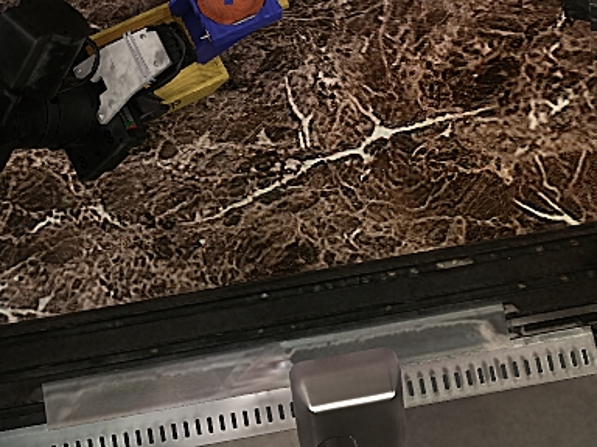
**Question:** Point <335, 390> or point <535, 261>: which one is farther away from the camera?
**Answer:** Point <535, 261>.

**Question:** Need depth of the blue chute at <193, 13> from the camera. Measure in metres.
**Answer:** About 1.27 metres.

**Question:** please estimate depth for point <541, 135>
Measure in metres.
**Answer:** About 1.28 metres.

